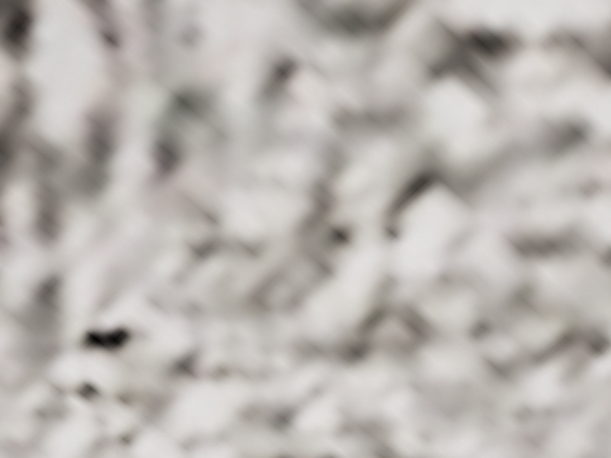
Operator: I'd like to know the distance between the surface at (x=231, y=419) and the surface at (x=445, y=317). Use inches. Format: JSON
Robot: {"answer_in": 1.6}
Operator: I'd like to know the distance between the surface at (x=54, y=278) and the surface at (x=147, y=5). Use inches. Format: JSON
Robot: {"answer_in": 2.0}
Operator: I'd like to know the distance between the surface at (x=317, y=99) and the surface at (x=466, y=183). Use inches. Format: JSON
Robot: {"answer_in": 1.1}
Operator: How far off is the surface at (x=54, y=278) from whoever took this picture? Use inches. Format: JSON
Robot: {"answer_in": 8.2}
Operator: Distance of the surface at (x=317, y=99) from the lens? Use inches. Format: JSON
Robot: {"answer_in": 7.9}
Operator: Measured from the camera, is the surface at (x=147, y=5) farther than the surface at (x=445, y=317)? Format: JSON
Robot: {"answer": false}
